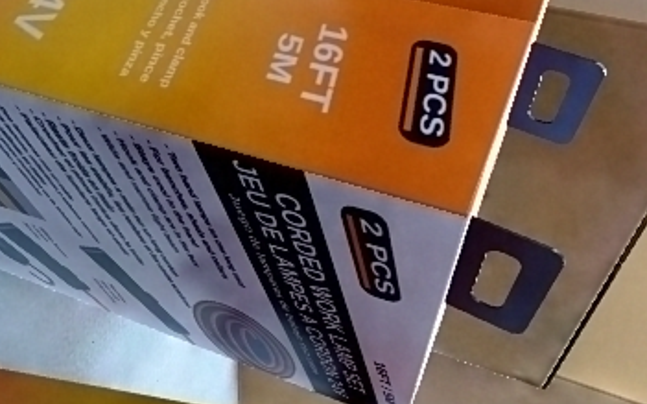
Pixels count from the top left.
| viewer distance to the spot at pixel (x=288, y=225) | 0.116 m. |
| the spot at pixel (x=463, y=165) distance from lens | 0.103 m. |
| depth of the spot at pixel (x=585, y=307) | 0.318 m. |
